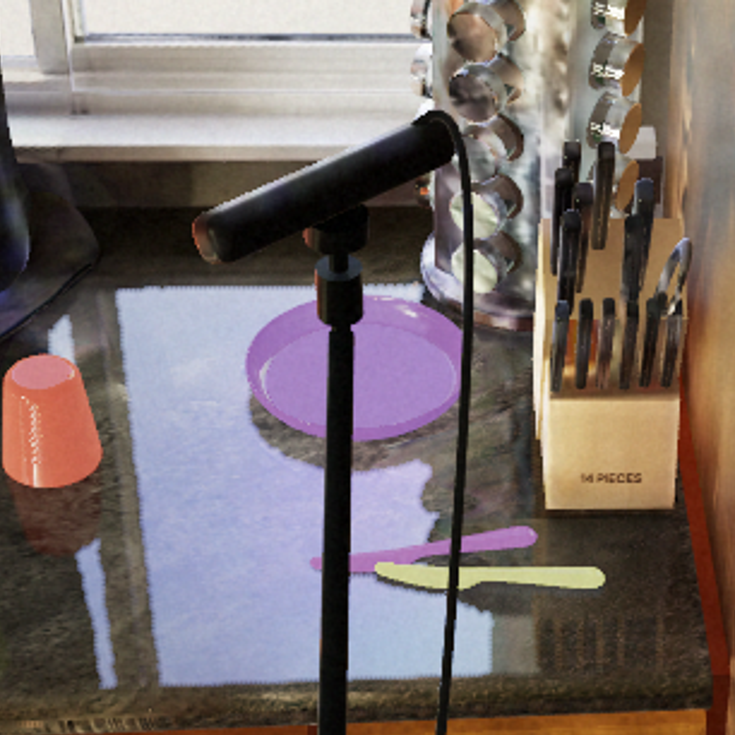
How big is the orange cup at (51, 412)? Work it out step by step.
True size ≈ 10.4 cm
Endpoints: (51, 355), (51, 487)
Size in pixels = 487 - 355 = 132 px
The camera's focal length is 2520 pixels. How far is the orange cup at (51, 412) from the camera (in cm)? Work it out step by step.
Distance from the camera = focal length · true size / size in pixels = 2520 · 10.4 / 132 = 198.5 cm
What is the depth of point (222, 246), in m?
1.411
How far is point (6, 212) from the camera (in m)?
2.097
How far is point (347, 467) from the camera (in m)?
1.472
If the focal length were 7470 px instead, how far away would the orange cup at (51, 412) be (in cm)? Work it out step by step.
Distance from the camera = focal length · true size / size in pixels = 7470 · 10.4 / 132 = 588.5 cm
